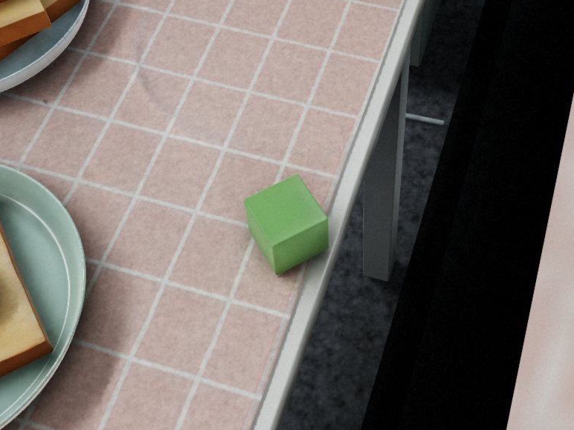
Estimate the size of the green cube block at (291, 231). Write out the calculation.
True size ~ 4.6 cm
Edge pixels: (268, 187), (306, 259)
Size in the image = sqrt((306 - 268)**2 + (259 - 187)**2) = 81 px
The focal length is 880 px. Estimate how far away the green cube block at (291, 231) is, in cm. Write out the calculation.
Depth = focal length * true size / size in the image = 880 * 4.6 / 81 = 50.0 cm
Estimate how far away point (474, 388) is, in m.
1.214
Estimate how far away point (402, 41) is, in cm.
58.3
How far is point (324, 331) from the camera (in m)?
1.264
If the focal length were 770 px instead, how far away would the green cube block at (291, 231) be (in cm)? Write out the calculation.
Depth = focal length * true size / size in the image = 770 * 4.6 / 81 = 43.7 cm
